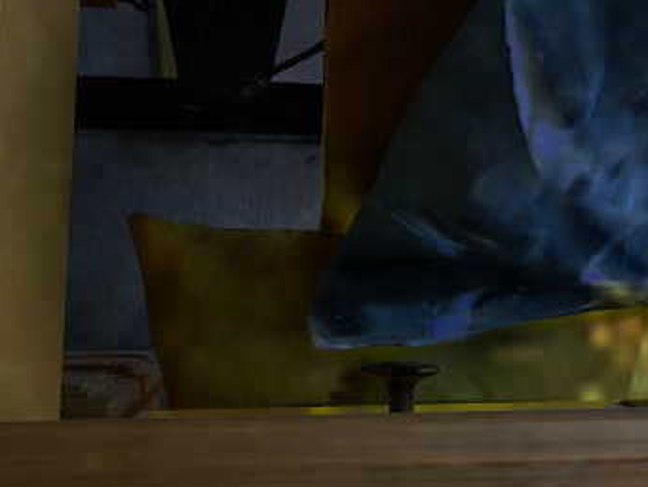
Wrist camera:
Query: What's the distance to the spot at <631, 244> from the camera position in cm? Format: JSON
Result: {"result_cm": 23.7}
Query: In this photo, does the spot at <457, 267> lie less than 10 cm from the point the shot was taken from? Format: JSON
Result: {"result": false}
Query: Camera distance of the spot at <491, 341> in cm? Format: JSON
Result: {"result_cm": 44.5}
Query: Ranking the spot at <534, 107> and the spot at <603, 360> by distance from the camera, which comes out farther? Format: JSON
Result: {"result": "spot at <603, 360>"}
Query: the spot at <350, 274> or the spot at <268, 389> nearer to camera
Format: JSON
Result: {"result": "spot at <350, 274>"}
